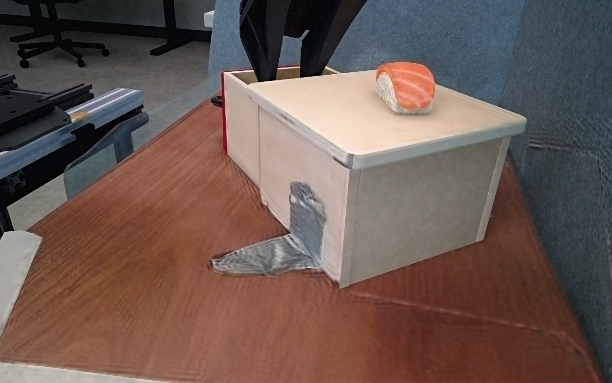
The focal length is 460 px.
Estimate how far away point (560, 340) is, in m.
0.27
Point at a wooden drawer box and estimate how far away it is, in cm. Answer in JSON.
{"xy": [397, 208], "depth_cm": 29.6}
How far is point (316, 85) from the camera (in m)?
0.36
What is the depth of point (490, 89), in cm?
71.2
